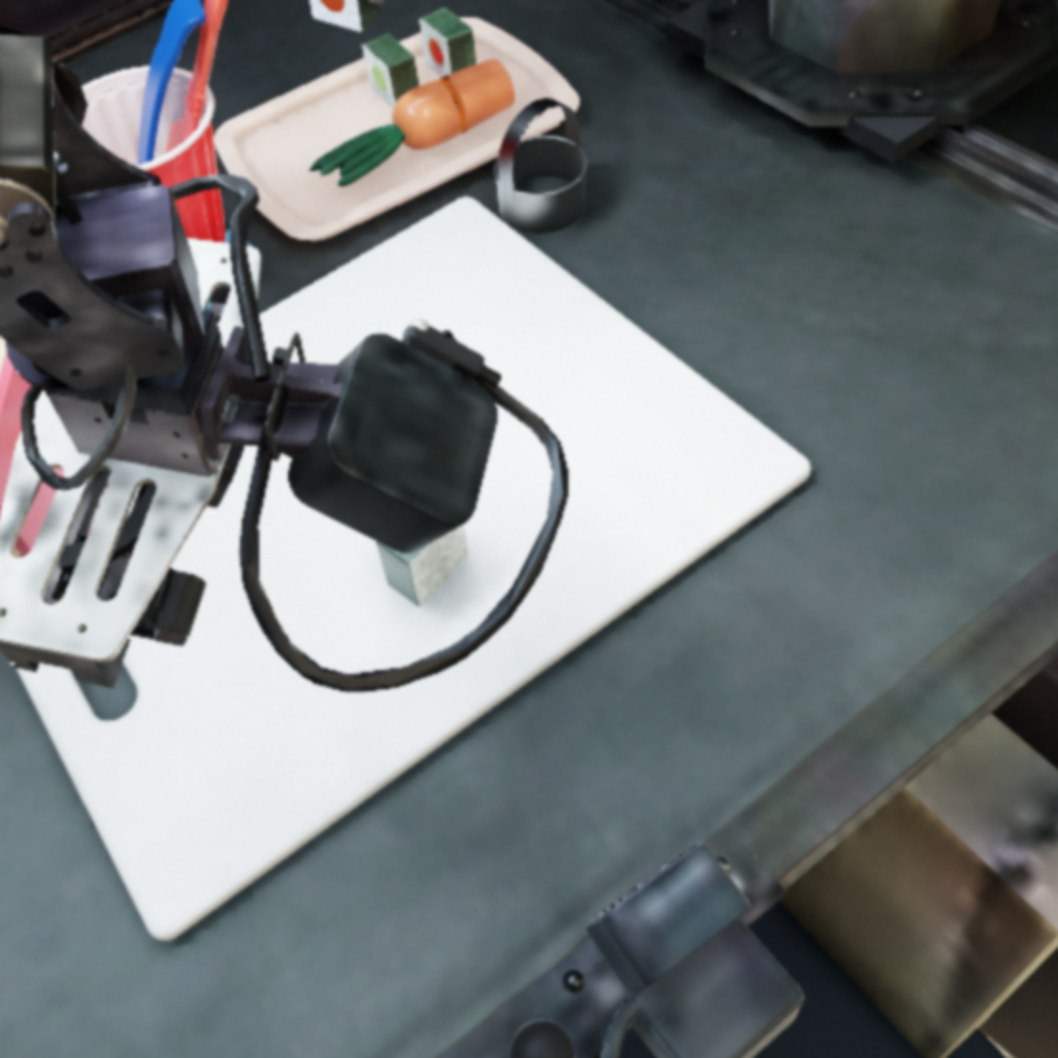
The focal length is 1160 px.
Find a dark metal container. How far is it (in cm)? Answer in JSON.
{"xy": [523, 162], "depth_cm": 72.2}
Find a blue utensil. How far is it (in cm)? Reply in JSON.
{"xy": [171, 39], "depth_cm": 62.5}
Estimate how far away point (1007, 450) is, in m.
0.549
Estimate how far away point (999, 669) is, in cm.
48.3
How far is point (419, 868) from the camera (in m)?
0.468
